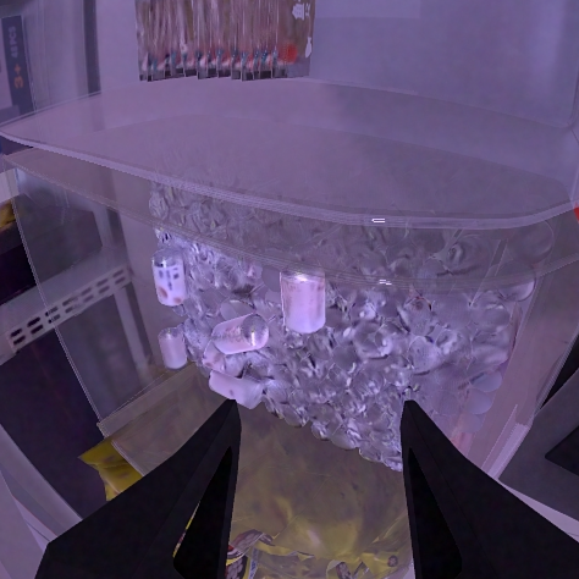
Range to the surface at column 509, row 557?
Approx. 0.048 m
I need to know which is nearer the camera, the surface at column 23, row 426 or the surface at column 367, row 340.
The surface at column 367, row 340
the camera and the surface at column 197, row 0 less than 0.3 m apart?
Yes
is the surface at column 470, row 376 more distant from the lens than the surface at column 158, row 285
No
Say the depth of the surface at column 248, row 338.
Approx. 0.251 m
